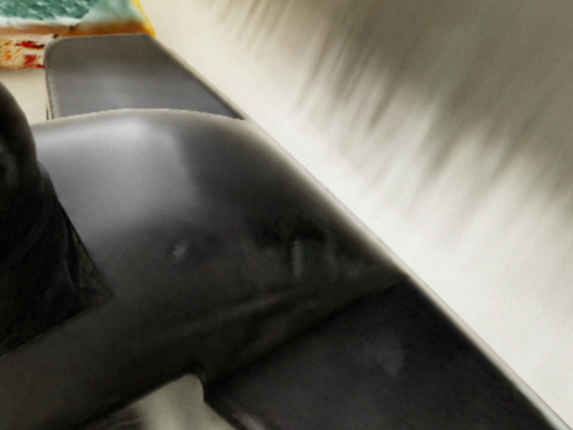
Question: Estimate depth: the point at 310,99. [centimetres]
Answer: 23.4 cm

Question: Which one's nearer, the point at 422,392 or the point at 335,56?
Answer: the point at 422,392

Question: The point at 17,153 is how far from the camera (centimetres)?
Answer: 7.5 cm

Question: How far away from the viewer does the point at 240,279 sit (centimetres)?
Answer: 10.4 cm

